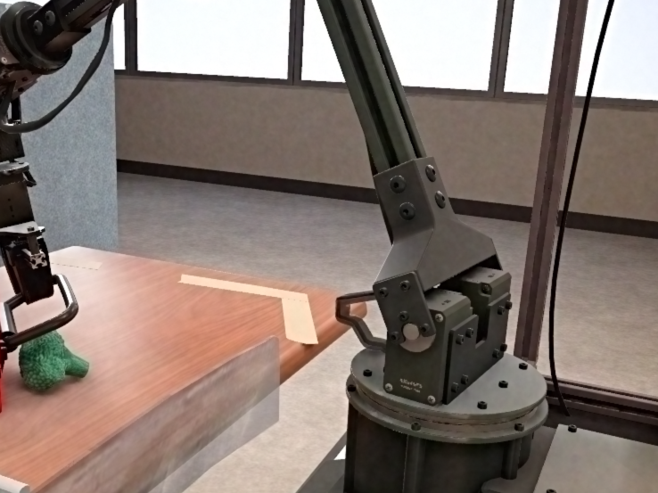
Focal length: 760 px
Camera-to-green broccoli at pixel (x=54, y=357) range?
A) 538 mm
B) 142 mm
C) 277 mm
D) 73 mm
A
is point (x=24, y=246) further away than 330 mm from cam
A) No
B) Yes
B
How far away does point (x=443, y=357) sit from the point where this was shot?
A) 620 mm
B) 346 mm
B
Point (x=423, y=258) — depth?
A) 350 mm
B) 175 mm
A
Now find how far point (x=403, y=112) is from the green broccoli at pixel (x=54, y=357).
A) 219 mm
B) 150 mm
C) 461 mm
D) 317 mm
D
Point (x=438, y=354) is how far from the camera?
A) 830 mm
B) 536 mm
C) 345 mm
C
